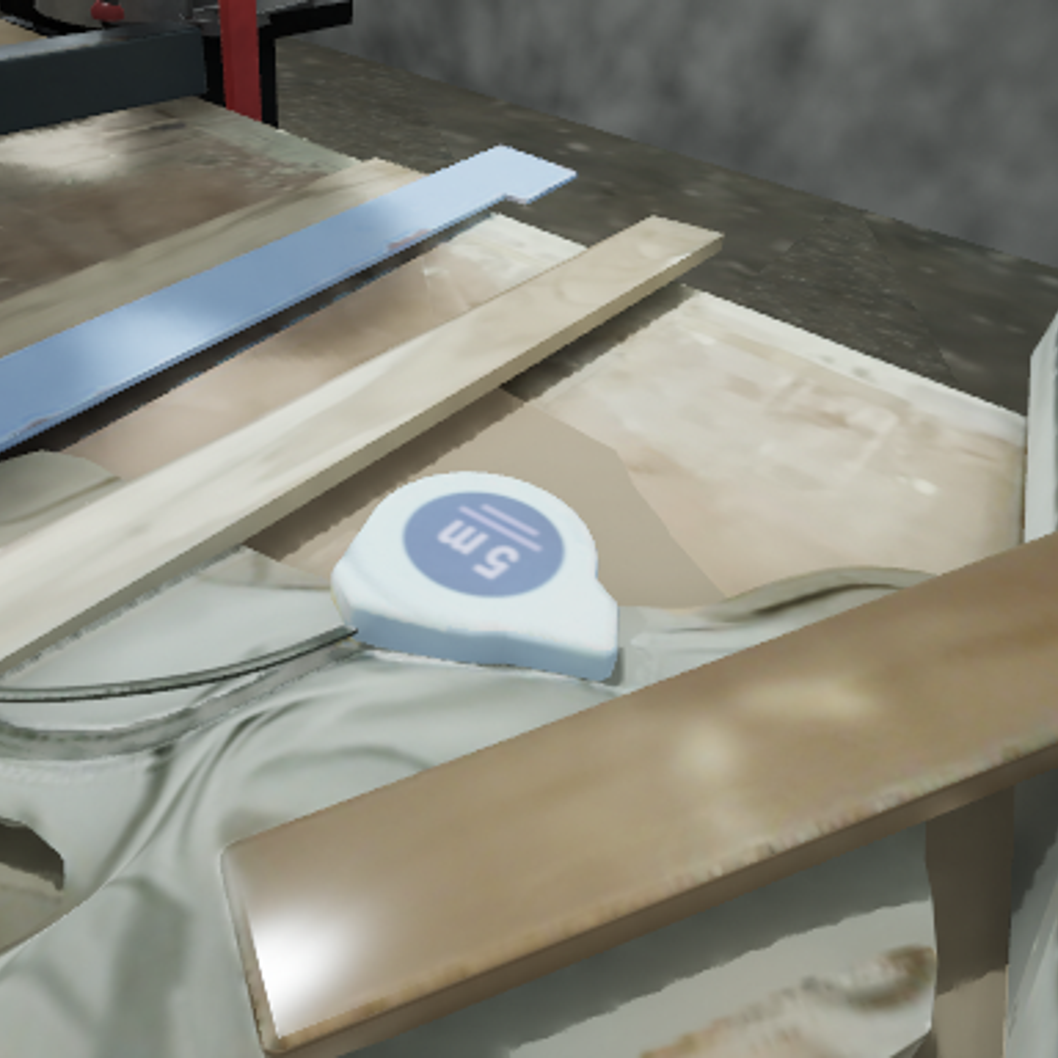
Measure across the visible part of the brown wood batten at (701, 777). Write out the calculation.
Actual size ≈ 3.8 cm
Endpoints: (664, 678), (745, 892)
Size in pixels = sqrt((745 - 664)^2 + (892 - 678)^2) = 229 px
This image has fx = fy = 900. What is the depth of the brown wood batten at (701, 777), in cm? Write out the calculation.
Distance = focal length * actual size / size in pixels = 900 * 3.8 / 229 = 14.9 cm
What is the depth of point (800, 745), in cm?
15.4
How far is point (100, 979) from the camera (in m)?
0.125
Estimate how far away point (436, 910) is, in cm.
13.2
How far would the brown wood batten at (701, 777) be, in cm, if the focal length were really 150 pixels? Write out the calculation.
Distance = focal length * actual size / size in pixels = 150 * 3.8 / 229 = 2.5 cm
